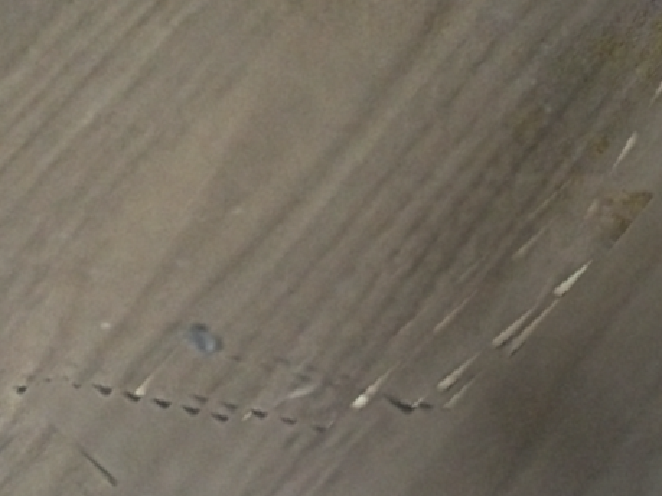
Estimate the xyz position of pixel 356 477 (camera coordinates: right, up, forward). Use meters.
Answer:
(0.006, -0.053, 0.293)

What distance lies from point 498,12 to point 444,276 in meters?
0.069

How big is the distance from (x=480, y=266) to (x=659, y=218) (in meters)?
0.044

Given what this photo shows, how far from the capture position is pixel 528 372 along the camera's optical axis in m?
0.299

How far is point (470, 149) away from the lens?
0.314m

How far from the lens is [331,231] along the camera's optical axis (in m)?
0.309

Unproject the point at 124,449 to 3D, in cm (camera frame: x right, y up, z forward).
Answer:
(-4.8, -4.7, 29.5)

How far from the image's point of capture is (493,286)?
30.5 cm

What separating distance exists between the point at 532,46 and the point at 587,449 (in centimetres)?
10.0

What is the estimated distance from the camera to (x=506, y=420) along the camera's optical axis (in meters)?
0.296

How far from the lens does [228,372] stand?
300mm

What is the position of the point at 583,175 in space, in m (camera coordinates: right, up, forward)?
(0.061, 0.017, 0.312)

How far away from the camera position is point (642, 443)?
294 mm

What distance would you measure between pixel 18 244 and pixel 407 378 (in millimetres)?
100

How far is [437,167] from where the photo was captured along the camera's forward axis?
313mm

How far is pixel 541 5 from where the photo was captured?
0.324 m

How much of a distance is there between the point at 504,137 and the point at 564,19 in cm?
3.5
